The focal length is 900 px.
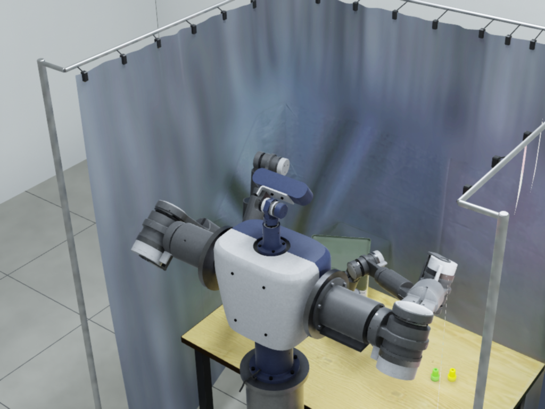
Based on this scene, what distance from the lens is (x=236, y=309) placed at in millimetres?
2248

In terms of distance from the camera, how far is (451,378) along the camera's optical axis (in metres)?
2.729

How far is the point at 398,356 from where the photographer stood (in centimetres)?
201.6

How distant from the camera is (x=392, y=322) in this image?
2.028 metres

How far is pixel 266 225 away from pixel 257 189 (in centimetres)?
60.3

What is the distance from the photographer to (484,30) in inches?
97.78

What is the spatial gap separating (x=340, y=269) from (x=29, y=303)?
2.019 m

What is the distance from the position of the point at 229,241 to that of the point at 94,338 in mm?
2063

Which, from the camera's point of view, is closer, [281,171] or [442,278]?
[442,278]

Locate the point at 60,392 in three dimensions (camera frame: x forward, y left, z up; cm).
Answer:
(379.8, 89.7, -79.3)

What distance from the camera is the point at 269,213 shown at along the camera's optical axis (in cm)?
214.0

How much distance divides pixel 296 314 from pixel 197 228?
39.6 cm

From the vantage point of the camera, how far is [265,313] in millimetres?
2182

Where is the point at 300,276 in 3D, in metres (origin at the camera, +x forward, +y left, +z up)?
(2.103, -0.067, -0.169)

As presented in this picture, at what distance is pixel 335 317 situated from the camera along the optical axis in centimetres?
210.2

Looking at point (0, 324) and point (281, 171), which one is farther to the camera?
point (0, 324)

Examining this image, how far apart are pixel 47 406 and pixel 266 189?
6.625ft

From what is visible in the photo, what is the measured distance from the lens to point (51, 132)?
2.413 m

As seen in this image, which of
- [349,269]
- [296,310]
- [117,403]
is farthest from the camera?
[117,403]

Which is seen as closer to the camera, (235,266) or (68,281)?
(235,266)

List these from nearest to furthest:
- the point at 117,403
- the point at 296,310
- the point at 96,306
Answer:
1. the point at 296,310
2. the point at 117,403
3. the point at 96,306

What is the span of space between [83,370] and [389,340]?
2.217 metres

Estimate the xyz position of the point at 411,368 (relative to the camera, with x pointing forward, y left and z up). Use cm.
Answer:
(202.8, -31.4, -36.9)
